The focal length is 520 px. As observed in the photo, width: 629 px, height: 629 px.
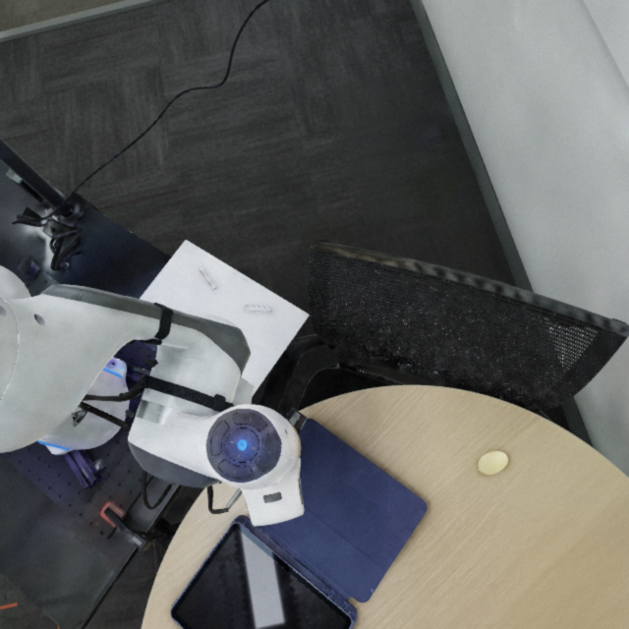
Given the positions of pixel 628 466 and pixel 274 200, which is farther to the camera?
pixel 274 200

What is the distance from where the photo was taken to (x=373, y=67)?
6.793ft

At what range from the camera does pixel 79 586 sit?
0.861 metres

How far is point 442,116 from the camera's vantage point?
77.42 inches

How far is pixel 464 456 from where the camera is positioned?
35.07 inches

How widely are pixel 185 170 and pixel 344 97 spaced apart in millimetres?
684

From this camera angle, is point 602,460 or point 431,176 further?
point 431,176

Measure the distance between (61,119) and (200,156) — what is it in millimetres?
641

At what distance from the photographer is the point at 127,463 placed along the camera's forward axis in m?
0.903

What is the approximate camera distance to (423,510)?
853 mm

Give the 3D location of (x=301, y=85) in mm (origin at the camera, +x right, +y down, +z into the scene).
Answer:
(-53, -918, 2078)

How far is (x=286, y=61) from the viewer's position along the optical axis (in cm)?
212.3

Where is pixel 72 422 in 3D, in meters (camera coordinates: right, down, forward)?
(-0.363, 0.161, 0.777)

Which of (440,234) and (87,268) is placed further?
(440,234)

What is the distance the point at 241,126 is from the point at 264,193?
324 millimetres

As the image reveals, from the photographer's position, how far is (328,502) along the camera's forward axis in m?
0.883

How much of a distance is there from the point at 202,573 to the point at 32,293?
24.50 inches

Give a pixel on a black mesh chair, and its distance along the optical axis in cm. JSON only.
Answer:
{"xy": [570, 384], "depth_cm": 82.9}
